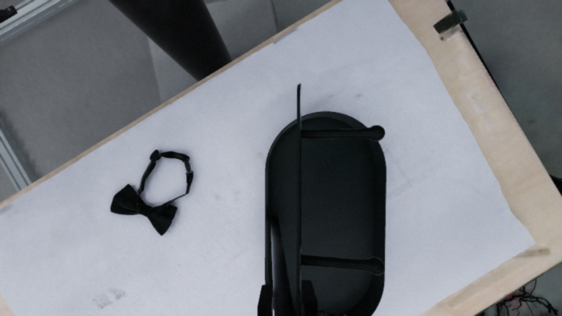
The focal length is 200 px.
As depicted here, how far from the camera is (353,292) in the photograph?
28.6cm

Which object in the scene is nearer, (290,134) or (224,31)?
(290,134)

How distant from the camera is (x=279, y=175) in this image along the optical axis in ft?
0.923

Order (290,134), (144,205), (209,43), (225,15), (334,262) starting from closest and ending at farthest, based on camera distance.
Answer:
1. (334,262)
2. (290,134)
3. (144,205)
4. (209,43)
5. (225,15)

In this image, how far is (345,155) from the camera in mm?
281

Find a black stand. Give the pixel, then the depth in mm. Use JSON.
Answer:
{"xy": [345, 210], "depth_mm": 283}

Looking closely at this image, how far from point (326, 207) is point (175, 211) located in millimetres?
233

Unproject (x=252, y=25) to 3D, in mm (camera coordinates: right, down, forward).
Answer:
(-101, -474, 701)

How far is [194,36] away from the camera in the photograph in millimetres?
372

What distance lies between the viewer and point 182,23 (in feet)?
1.085

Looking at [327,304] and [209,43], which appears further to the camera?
[209,43]

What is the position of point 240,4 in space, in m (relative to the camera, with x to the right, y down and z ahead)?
(-0.146, -0.552, 0.700)

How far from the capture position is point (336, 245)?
0.284m

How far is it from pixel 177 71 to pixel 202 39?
38.2 centimetres

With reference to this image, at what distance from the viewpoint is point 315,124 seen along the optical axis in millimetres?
280

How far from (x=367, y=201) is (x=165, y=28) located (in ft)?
1.392

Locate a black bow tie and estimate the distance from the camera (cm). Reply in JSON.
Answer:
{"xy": [158, 216], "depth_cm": 30.4}

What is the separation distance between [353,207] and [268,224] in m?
0.125

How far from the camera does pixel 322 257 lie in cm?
10.1
